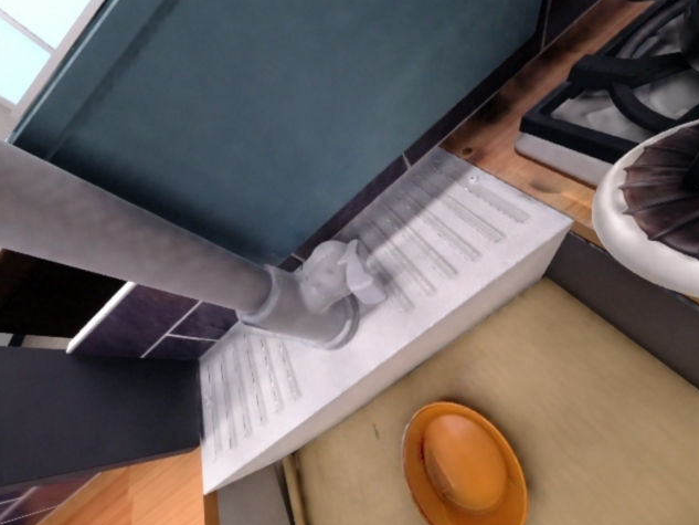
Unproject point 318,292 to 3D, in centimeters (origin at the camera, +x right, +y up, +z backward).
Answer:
(-1.8, -1.7, -13.1)

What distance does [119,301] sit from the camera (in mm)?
161

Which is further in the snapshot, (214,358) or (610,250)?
(214,358)

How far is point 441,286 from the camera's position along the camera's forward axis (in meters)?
0.150

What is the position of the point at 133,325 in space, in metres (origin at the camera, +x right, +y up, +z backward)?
(-0.170, -0.050, -0.179)

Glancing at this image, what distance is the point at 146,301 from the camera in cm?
17.0

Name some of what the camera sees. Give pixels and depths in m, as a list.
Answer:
- tap spout (89, 239): 0.065 m
- tap lever (336, 264): 0.126 m
- orange cup (463, 449): 0.182 m

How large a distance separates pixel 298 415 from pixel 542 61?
0.326 meters

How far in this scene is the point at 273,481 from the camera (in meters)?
0.226

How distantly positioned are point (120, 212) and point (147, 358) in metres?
0.207

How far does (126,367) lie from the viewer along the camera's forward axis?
19.3 centimetres

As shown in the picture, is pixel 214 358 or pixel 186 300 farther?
pixel 214 358

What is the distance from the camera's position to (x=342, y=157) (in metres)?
0.129

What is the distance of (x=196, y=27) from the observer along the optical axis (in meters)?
0.070

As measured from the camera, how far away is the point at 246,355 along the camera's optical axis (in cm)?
21.0

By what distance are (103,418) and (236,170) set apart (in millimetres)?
206

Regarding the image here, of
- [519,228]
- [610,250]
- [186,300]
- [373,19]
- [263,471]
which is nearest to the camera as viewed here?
[610,250]

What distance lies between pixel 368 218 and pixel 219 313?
164 millimetres
